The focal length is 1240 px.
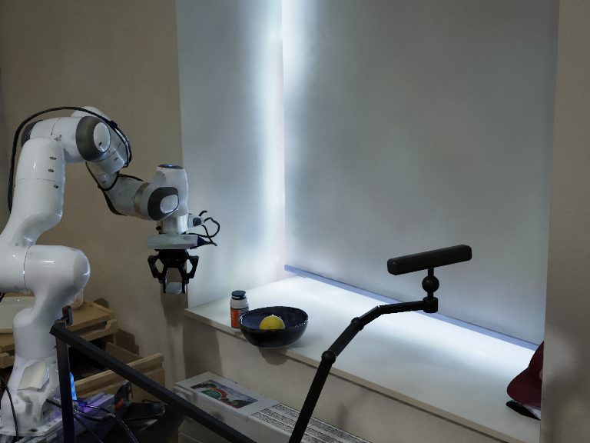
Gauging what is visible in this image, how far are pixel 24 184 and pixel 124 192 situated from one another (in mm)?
492

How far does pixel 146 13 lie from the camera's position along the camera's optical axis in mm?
3410

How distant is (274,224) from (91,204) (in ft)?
1.89

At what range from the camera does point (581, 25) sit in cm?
239.1

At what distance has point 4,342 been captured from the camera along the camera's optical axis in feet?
11.23

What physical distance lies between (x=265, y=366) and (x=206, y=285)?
355mm

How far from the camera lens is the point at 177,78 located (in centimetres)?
336.5

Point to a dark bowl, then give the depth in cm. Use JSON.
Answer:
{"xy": [280, 338], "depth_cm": 318.7}

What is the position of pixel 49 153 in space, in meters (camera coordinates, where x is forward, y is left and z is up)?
(2.767, 0.547, 0.151)

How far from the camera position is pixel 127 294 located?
375.6 centimetres

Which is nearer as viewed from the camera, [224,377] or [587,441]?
[587,441]

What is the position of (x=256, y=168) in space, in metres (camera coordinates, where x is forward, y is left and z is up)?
(3.610, 0.113, 0.153)

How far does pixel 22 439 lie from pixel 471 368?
43.46 inches

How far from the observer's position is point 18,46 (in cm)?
393.4

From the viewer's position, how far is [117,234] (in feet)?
12.25

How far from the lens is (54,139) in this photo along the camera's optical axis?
282.4cm

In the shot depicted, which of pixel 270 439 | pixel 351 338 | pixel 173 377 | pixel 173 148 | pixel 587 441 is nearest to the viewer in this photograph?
pixel 351 338

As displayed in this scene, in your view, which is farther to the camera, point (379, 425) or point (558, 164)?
point (379, 425)
